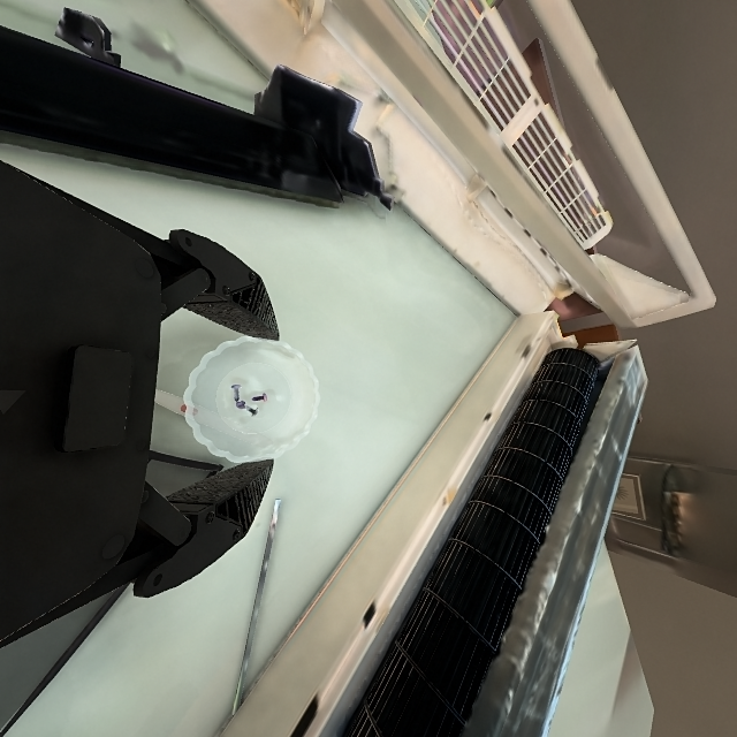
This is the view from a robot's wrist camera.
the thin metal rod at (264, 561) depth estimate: 23.8 cm
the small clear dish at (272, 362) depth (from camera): 19.8 cm
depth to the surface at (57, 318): 4.9 cm
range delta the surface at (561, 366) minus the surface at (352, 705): 21.7 cm
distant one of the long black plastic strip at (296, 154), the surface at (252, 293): the long black plastic strip at (296, 154)
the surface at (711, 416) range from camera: 117.4 cm
